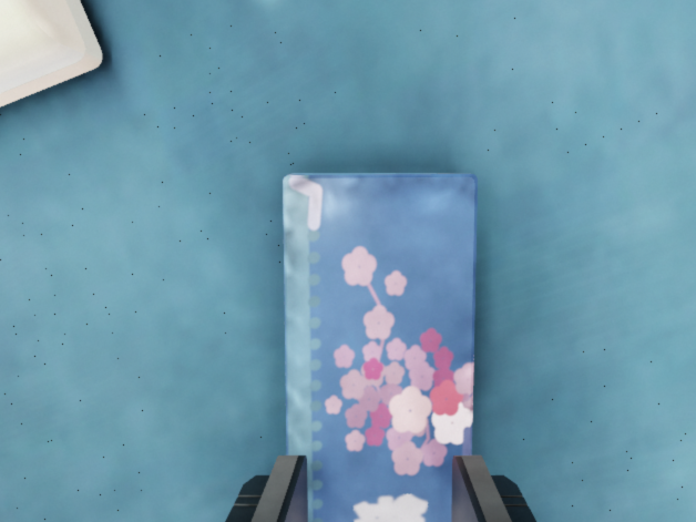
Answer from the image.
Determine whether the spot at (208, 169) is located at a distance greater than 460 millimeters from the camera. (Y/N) N
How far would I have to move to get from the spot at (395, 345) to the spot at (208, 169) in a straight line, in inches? Just about 3.2 inches.
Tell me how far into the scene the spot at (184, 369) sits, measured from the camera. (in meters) Roughly 0.204 meters from the viewpoint.
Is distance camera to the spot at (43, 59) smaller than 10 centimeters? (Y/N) N
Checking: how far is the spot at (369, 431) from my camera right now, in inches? Looks like 6.6 inches.
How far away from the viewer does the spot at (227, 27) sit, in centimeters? I'd say 19.2 centimeters.
